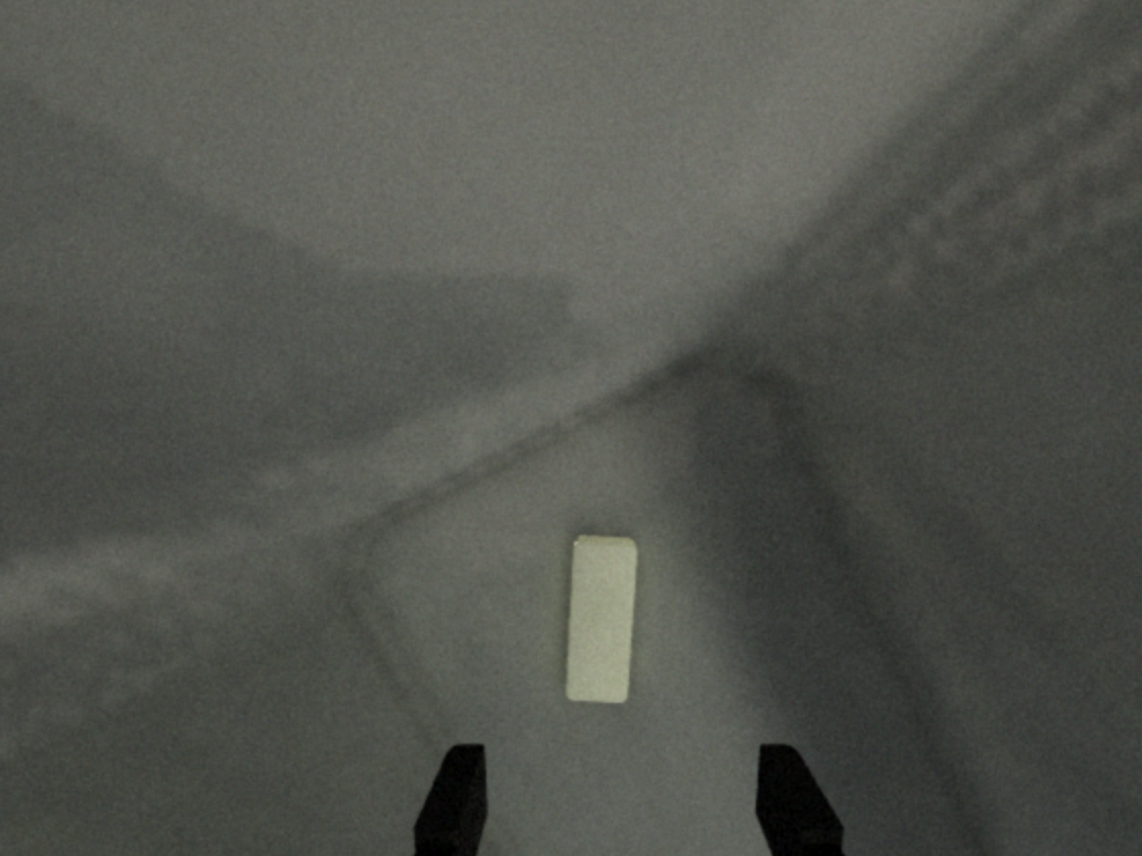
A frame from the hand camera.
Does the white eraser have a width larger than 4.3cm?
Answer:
no
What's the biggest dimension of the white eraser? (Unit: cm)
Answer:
7.9cm
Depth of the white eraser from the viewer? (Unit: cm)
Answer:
18.0cm
